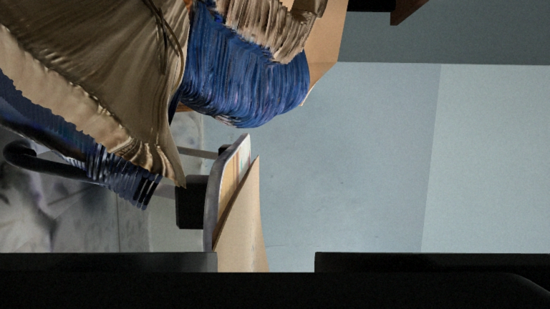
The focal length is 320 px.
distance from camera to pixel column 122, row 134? 228 mm
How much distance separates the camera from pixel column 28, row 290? 30 mm
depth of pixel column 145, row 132 230 mm
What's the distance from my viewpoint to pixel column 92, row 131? 241 mm
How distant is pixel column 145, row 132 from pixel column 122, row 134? 16 mm
